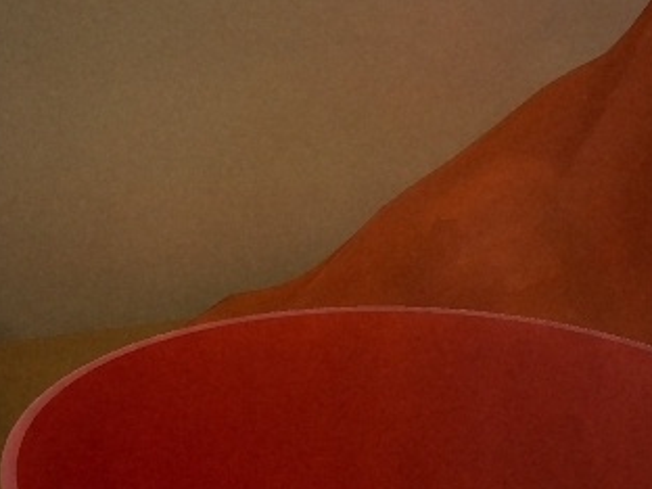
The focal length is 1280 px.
Measured from the camera, pixel [648, 249] is 23.9 cm away.
From where the picture was taken, pixel [581, 464] is about 15.0 cm away.
The straight-line distance between pixel [270, 30] and pixel [581, 464] is 27.2 cm.
Along the camera's viewing axis, pixel [596, 464] is 14.9 cm out.
The estimated depth of pixel [270, 30] from the camera is 40.2 cm.
The depth of pixel [475, 433] is 15.6 cm.
Depth-wise, of pixel [170, 59] and pixel [241, 427], the nearer is pixel [241, 427].
Pixel [648, 249] and pixel [475, 433] sit about 9.6 cm from each other.
